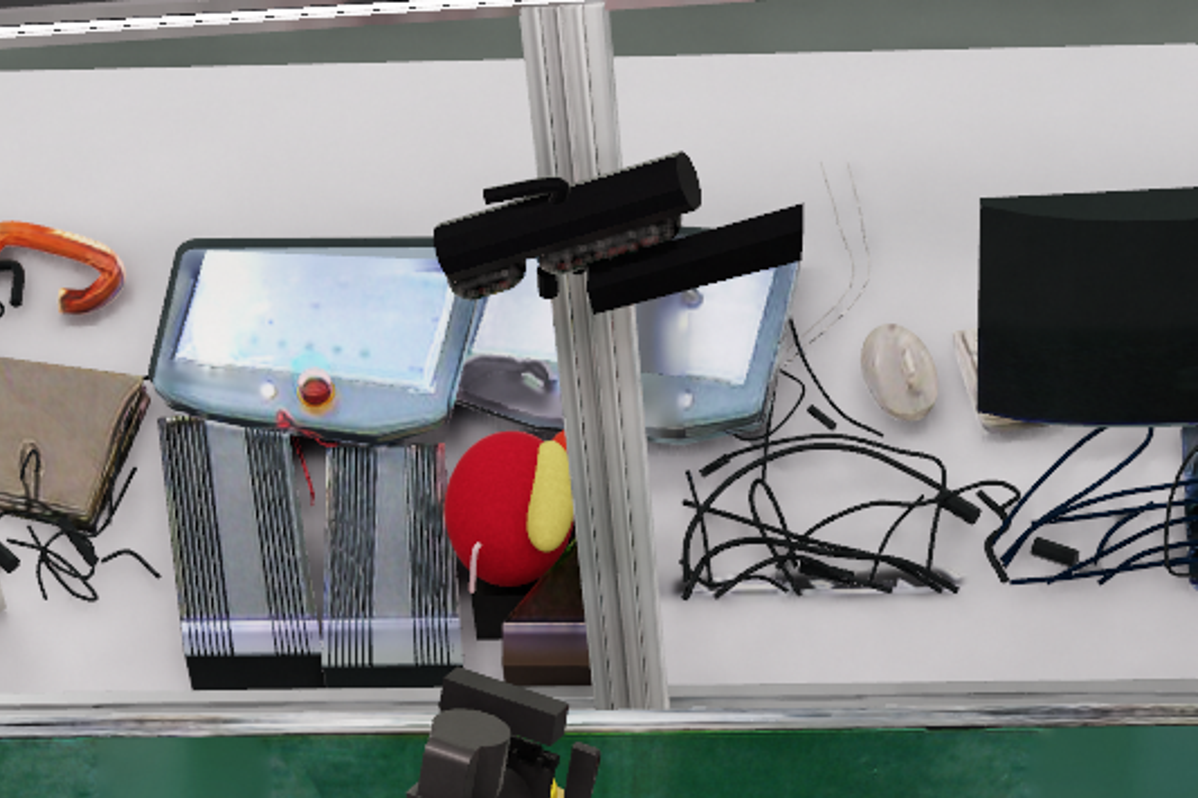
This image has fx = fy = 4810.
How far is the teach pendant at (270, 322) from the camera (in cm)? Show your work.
Physical size ≈ 29.0 cm
Edge pixels: (162, 307), (466, 350)
Size in pixels = √((466 - 162)² + (350 - 307)²) = 307 px
Distance from the camera = focal length · physical size / size in pixels = 4810 · 29.0 / 307 = 454.4 cm
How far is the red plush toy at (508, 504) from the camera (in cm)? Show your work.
Physical size ≈ 14.0 cm
Edge pixels: (500, 431), (517, 586)
Size in pixels = √((517 - 500)² + (586 - 431)²) = 156 px
Distance from the camera = focal length · physical size / size in pixels = 4810 · 14.0 / 156 = 431.7 cm
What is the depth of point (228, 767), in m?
3.917
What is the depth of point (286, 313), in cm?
443.2
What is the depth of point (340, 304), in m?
4.433
